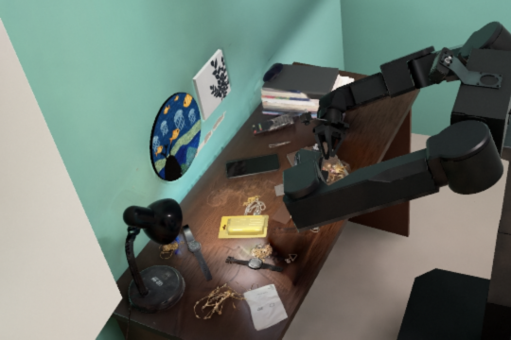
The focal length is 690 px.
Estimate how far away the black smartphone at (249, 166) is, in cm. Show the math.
Real size ≈ 16.7 cm
Edges: (226, 171), (279, 161)
Size in the image = sqrt((279 - 226)^2 + (171 - 161)^2) = 54 px
Distance from the camera = focal length * real size / size in the image = 690 * 16.7 / 54 = 213.4 cm
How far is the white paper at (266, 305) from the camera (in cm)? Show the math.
Real size ≈ 8.2 cm
Edges: (250, 311), (281, 301)
Size in the image = sqrt((281 - 250)^2 + (311 - 301)^2) = 33 px
Distance from the camera = focal length * real size / size in the image = 690 * 8.2 / 33 = 171.5 cm
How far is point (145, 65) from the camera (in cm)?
179.3
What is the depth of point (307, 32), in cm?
275.5
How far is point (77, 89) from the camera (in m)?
1.570
